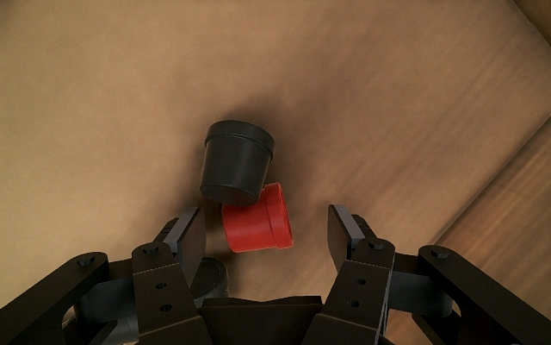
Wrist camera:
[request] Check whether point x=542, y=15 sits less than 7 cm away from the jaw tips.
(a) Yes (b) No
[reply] b
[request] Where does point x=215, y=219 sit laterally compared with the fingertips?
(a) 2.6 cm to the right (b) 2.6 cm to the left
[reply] b
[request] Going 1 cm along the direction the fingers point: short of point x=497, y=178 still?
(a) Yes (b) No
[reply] a
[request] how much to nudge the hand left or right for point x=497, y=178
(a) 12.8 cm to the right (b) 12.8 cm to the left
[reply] a
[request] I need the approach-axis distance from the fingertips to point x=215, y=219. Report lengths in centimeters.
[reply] 1.2 cm
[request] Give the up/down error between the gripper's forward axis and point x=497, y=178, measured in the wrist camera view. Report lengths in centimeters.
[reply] 1.4 cm up
